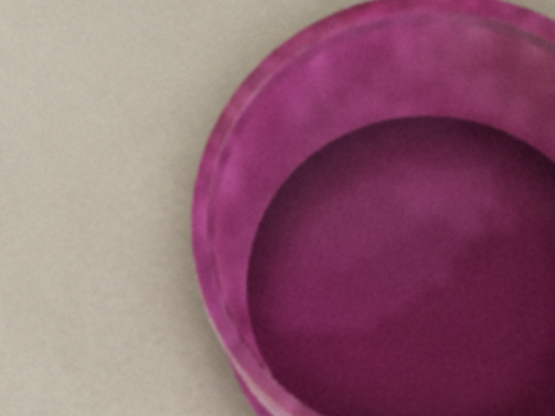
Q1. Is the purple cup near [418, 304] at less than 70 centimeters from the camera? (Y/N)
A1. Y

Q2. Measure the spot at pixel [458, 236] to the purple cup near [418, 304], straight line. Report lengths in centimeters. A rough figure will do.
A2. 1 centimeter

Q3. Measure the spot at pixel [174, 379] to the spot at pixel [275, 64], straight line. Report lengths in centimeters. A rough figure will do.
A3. 5 centimeters

